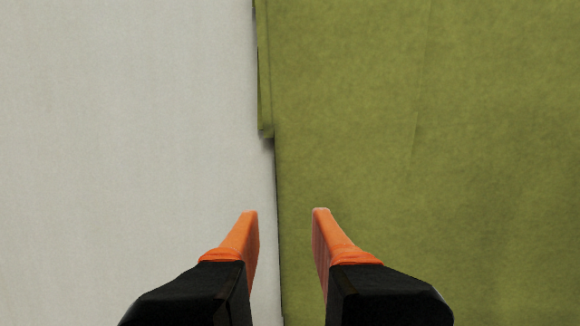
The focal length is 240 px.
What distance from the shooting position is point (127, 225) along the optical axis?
0.178 m

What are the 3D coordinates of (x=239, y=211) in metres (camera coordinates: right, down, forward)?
(-0.035, 0.034, 0.169)

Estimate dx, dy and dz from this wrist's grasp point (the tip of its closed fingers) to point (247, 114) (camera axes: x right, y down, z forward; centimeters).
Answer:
(-2.4, -6.2, 2.4)

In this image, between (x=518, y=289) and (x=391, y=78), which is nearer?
(x=391, y=78)

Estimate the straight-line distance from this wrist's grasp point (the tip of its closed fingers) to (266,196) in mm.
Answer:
42

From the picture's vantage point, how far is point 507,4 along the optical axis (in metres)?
0.119

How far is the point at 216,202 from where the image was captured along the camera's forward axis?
168 millimetres

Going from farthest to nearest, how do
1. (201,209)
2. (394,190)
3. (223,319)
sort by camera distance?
(201,209)
(394,190)
(223,319)

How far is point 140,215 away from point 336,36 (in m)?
0.176

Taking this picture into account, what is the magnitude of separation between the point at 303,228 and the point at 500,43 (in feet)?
0.495

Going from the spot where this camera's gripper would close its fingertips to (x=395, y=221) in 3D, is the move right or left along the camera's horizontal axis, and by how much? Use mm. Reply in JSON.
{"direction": "right", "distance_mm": 71}

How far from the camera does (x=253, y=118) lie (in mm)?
149

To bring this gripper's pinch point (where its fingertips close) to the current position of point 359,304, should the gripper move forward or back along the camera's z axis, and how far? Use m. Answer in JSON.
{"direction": "back", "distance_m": 0.071}

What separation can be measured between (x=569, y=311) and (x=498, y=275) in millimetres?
61

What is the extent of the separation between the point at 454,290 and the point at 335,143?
5.46 inches

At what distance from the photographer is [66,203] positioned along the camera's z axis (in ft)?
0.576

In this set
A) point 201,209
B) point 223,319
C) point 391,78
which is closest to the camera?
point 223,319

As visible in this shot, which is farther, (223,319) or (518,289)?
(518,289)

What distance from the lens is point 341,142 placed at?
0.141m

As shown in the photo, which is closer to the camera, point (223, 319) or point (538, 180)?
point (223, 319)

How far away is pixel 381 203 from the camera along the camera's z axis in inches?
6.04

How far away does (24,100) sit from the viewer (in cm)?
15.5

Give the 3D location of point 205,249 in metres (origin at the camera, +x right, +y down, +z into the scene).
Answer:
(-0.063, 0.065, 0.180)

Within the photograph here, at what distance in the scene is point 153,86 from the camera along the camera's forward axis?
14.7cm

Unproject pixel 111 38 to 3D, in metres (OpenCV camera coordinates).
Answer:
(-0.104, -0.073, 0.141)

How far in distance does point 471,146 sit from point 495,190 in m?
0.034

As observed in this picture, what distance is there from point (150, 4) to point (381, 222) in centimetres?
18.9
